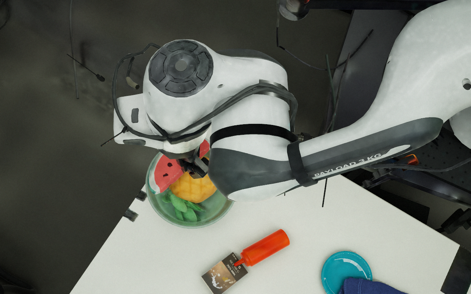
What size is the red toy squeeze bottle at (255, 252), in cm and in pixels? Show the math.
Real size ≈ 11.4 cm
Edge pixels: (234, 265), (287, 235)
Apparent size = √((287 − 234)² + (265 − 235)²) = 61 px
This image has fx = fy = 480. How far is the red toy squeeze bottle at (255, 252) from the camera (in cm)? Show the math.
Distance = focal length × real size ÷ apparent size = 480 × 11.4 ÷ 61 = 89.7 cm
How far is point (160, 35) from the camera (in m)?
1.925
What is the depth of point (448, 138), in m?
1.083
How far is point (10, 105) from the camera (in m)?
1.758
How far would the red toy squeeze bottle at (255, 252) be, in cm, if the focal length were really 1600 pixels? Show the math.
Distance = focal length × real size ÷ apparent size = 1600 × 11.4 ÷ 61 = 299.0 cm
